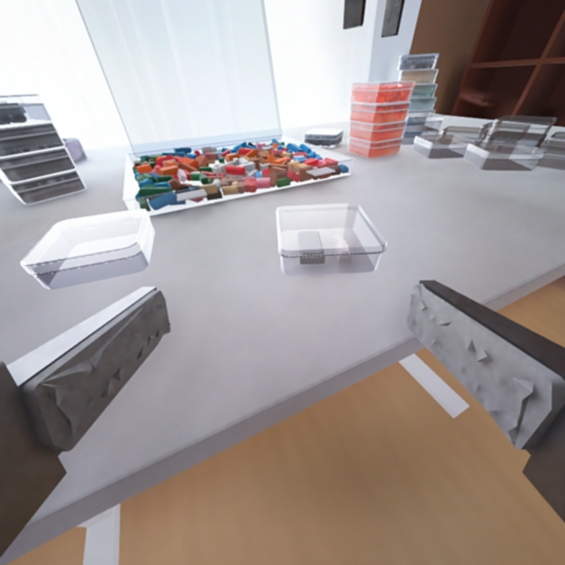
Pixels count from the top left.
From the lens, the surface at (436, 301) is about 59 mm away.
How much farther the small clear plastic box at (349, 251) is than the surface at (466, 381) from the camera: 68 mm.
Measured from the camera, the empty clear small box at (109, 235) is 135 mm away.
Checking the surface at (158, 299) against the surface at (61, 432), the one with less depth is the surface at (61, 432).
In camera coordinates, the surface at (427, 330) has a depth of 63 mm.
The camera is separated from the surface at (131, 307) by 60 mm.
